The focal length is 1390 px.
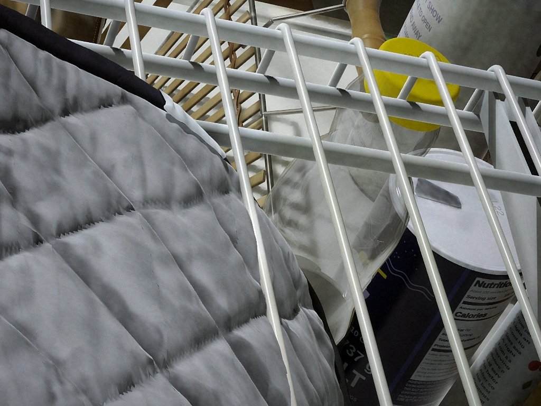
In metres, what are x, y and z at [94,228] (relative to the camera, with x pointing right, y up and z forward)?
(-0.039, -0.006, 0.306)

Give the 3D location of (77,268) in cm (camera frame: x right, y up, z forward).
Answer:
(-4.0, -1.4, 29.2)

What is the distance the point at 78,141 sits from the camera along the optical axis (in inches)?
12.86

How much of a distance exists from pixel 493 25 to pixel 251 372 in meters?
0.516

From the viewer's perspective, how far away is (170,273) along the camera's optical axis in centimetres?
31.1

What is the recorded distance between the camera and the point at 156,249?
0.313 metres

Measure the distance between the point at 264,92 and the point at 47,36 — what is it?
11.6 cm

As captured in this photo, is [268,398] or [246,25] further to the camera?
[246,25]

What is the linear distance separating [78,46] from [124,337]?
9.6 cm

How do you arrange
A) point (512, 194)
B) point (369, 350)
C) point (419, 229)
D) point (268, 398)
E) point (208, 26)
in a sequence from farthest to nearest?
point (512, 194), point (208, 26), point (419, 229), point (369, 350), point (268, 398)

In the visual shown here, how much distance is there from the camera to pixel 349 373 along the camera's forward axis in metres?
0.724

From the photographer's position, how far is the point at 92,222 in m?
0.308

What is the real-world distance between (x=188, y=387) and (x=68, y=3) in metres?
0.159

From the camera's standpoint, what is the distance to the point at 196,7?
1.025 meters

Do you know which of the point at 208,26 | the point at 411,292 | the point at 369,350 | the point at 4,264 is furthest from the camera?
the point at 411,292

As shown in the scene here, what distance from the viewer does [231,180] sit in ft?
1.205

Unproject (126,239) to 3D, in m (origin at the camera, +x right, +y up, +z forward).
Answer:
(-0.032, -0.008, 0.308)

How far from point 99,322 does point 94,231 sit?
0.032 metres

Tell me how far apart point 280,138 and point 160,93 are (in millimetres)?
43

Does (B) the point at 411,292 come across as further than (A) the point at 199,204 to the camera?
Yes

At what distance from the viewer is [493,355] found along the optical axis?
774 millimetres

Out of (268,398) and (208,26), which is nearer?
(268,398)

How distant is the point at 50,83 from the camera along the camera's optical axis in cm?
33.0
